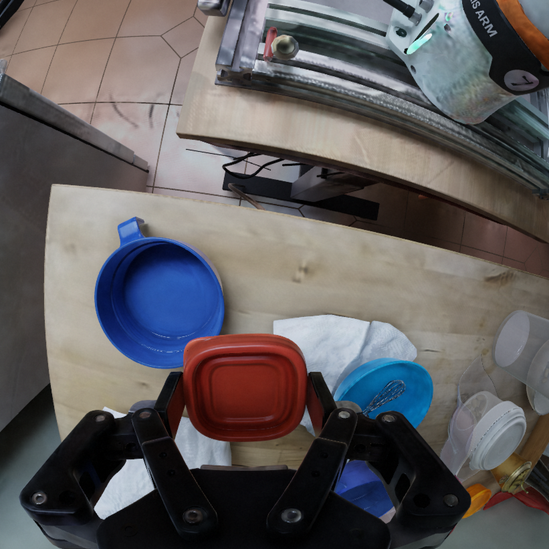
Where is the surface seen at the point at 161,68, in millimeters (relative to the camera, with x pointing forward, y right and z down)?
(982, -466, -878)

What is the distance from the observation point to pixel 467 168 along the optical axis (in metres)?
0.322

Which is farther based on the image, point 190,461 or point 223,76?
point 223,76

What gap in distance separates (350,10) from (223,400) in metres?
0.441

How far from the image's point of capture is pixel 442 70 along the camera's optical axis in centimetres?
21.4

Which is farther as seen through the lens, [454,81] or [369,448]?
[454,81]

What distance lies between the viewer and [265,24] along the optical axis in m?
0.237

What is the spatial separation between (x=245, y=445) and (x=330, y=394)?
227 millimetres

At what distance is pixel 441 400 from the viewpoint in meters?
0.322

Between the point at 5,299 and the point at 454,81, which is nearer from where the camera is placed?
the point at 454,81

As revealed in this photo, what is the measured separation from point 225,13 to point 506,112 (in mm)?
380

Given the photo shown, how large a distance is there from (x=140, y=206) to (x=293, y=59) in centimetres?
20.7

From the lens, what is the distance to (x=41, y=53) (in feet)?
2.835

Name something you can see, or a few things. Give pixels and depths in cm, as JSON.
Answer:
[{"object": "tall clear jar", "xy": [548, 360], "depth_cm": 21.7}, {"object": "small red container", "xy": [264, 384], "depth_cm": 15.5}, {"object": "white round tableware", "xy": [493, 453], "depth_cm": 24.9}, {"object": "blue cup", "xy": [176, 302], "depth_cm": 26.0}]

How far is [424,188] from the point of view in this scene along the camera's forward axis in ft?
1.066

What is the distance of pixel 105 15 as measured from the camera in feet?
2.879

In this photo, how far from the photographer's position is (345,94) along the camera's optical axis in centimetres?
25.3

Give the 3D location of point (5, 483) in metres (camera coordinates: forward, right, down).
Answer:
(0.298, -0.510, 0.423)
